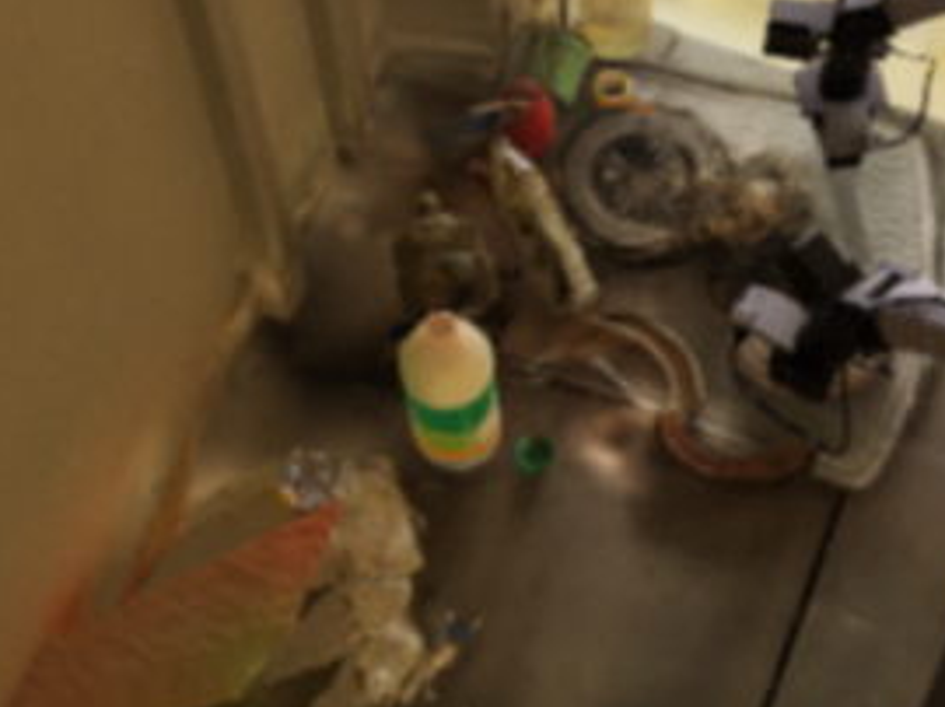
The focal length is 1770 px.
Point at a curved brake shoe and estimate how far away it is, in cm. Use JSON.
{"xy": [607, 323], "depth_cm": 203.3}
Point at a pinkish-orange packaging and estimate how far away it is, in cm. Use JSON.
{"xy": [232, 624], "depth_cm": 170.8}
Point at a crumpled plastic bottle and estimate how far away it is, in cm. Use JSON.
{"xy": [540, 222], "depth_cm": 203.8}
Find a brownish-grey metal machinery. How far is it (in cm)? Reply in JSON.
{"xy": [432, 246], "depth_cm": 198.4}
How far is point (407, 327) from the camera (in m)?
2.014
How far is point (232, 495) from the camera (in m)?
1.858
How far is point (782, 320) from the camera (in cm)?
188.1
